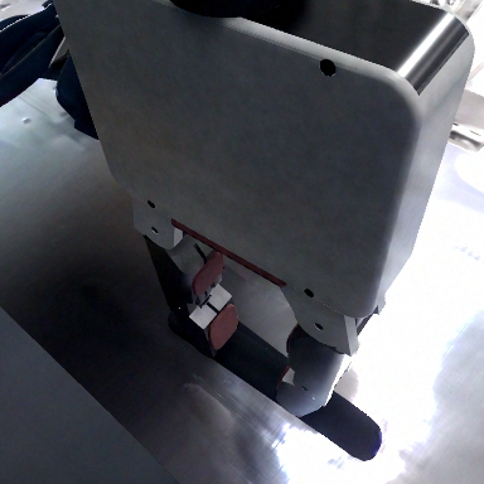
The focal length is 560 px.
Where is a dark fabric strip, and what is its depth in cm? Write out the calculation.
Pixel: (338, 412)
Edge pixels: (331, 441), (355, 407)
Apparent size = sqrt((355 - 331)^2 + (441 - 407)^2) = 42 px
True size ≈ 3.1 cm
Distance from the camera = focal length * true size / apparent size = 560 * 3.1 / 42 = 41.3 cm
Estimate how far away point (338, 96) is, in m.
0.16
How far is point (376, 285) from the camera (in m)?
0.22
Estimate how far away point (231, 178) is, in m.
0.23
